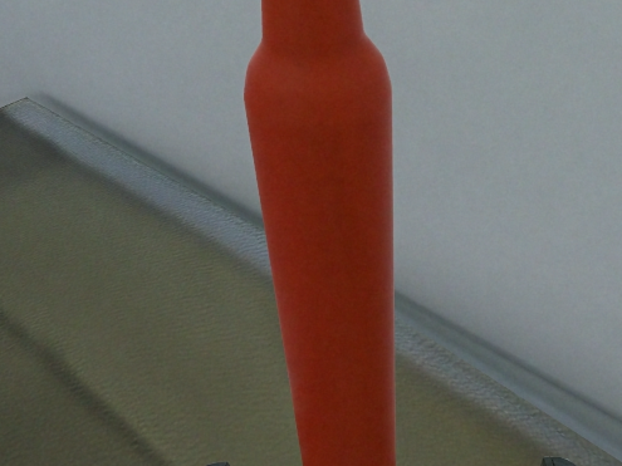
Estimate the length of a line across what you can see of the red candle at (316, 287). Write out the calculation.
Real size ~ 1.1 cm
Edge pixels: (274, 288), (394, 287)
Size in the image = sqrt((394 - 274)**2 + (288 - 287)**2) = 120 px
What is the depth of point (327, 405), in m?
0.072
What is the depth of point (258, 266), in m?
0.342
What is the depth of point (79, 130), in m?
0.446
